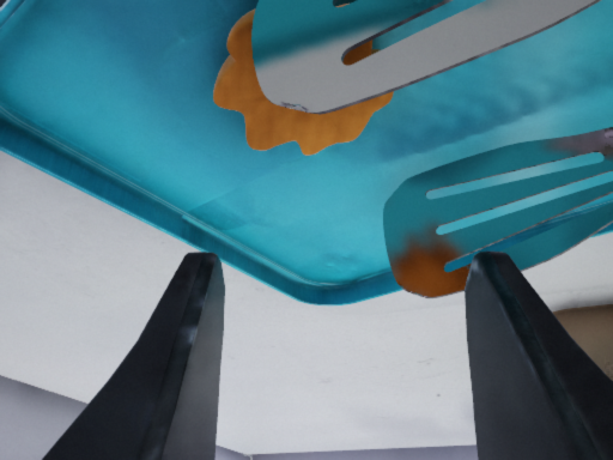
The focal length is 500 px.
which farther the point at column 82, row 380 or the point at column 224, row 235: The point at column 82, row 380
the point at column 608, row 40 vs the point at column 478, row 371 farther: The point at column 608, row 40
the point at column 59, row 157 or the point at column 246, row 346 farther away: The point at column 246, row 346
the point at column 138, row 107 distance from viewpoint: 6 inches
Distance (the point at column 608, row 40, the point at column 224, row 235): 6 inches
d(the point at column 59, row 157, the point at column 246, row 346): 9 inches
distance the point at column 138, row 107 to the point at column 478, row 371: 5 inches
